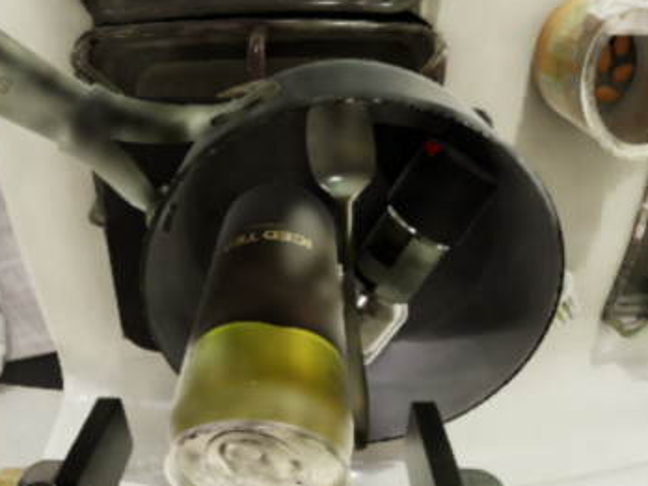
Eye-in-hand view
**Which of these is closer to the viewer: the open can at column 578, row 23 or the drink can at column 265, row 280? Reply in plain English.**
The drink can is the nearer one.

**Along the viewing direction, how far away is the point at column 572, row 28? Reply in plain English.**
That's 21.5 cm.

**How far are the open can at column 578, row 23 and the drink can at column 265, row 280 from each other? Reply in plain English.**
Best guess: 20.6 cm.

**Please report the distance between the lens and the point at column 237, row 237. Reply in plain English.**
Depth: 19.1 cm.

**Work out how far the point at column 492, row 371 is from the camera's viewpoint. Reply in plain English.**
The point at column 492, row 371 sits about 20.9 cm away.

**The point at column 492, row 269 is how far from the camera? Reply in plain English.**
Approximately 23.9 cm.

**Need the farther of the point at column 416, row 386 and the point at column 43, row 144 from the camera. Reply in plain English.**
I think the point at column 43, row 144.

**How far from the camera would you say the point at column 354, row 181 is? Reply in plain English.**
Maybe 22.6 cm.

